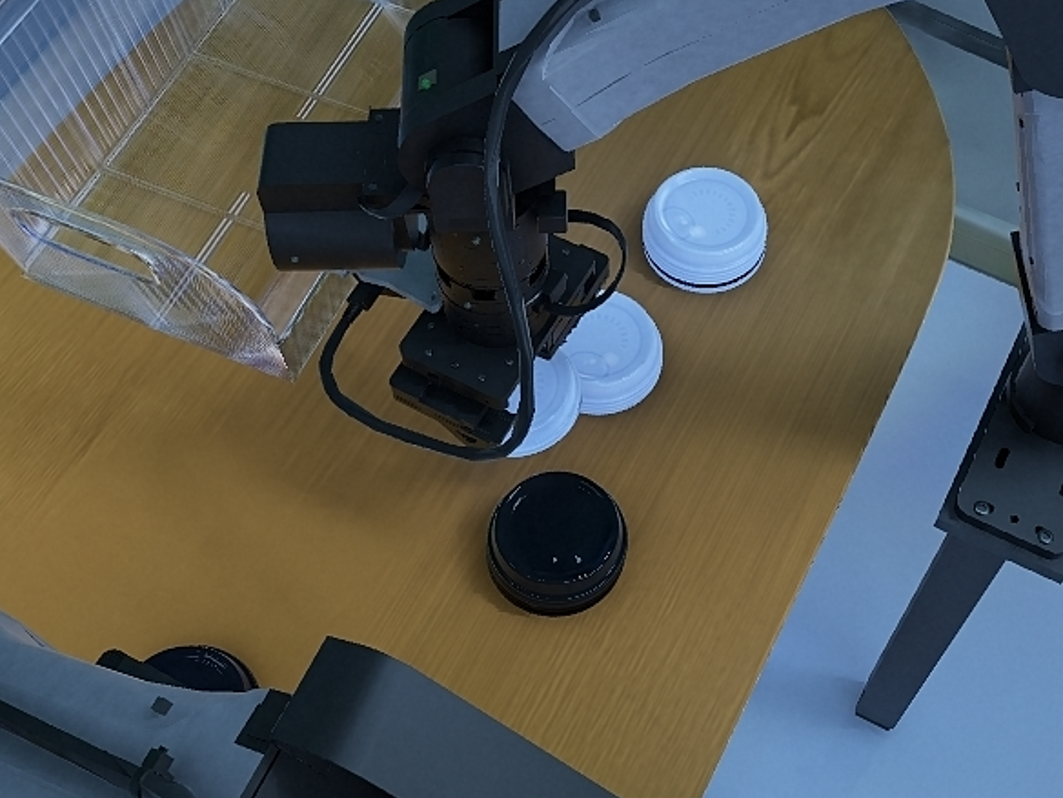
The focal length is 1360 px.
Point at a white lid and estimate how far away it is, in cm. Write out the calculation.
Position in the image: (690, 235)
Edges: (642, 222), (766, 222)
Span in the image = 766 - 642 = 124 px
Real span ≈ 8.1 cm
Distance = focal length · real span / span in the image = 1360 · 8.1 / 124 = 88.8 cm
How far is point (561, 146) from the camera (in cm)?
56.5
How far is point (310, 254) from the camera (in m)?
0.630
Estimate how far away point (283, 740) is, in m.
0.301
